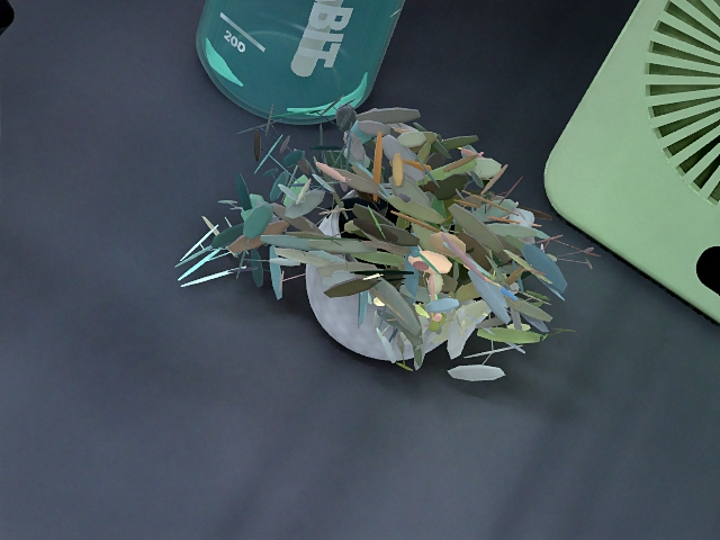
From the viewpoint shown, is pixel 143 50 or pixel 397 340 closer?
pixel 397 340

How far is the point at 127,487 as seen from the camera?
73.5cm

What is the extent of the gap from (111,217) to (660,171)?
0.719 ft

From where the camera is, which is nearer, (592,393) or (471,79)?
(592,393)

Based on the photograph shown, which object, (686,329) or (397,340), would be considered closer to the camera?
(397,340)

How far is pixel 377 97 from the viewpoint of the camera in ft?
3.016

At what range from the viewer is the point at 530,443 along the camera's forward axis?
802 millimetres

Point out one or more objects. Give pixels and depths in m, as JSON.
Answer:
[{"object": "small potted plant", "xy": [376, 243], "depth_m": 0.758}]

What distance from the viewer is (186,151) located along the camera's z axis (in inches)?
33.92

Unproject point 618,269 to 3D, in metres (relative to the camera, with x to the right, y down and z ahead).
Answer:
(0.105, 0.000, 0.885)

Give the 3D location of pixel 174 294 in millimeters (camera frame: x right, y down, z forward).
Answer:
(-68, 9, 805)

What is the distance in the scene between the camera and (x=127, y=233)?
0.820 meters

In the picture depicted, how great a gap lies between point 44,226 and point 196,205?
0.063 m

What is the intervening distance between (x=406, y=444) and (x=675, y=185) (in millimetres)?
168

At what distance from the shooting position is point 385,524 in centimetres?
75.5

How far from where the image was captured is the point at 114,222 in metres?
0.822

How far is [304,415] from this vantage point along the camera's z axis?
780 mm

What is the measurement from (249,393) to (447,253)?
0.291ft
